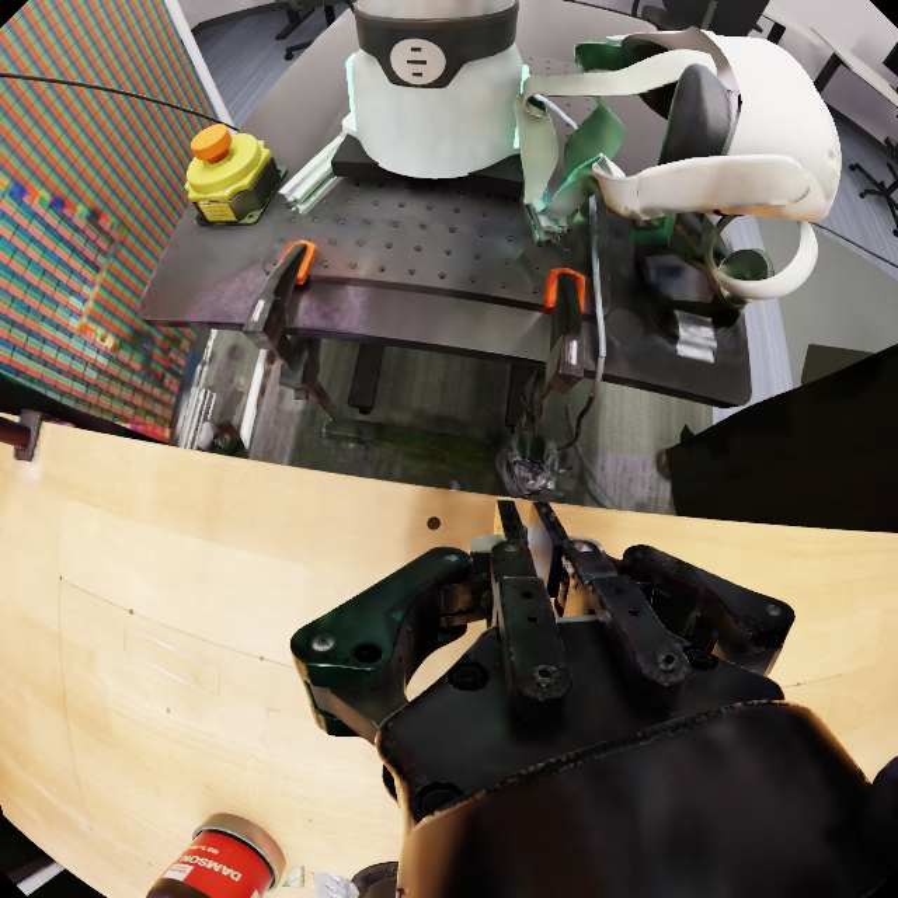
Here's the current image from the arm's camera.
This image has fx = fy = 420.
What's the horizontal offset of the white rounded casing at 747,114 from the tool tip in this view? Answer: right by 13.5 centimetres
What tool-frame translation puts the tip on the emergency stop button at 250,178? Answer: left by 21.4 centimetres, then up by 23.6 centimetres, then forward by 21.6 centimetres
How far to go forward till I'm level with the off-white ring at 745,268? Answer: 13.2 centimetres
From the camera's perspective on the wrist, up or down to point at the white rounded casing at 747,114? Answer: up
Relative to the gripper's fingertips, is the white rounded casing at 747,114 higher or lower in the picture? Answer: higher
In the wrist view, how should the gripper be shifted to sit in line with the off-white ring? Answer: right by 20.9 centimetres, then up by 14.4 centimetres
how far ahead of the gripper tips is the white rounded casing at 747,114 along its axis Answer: 2.8 centimetres
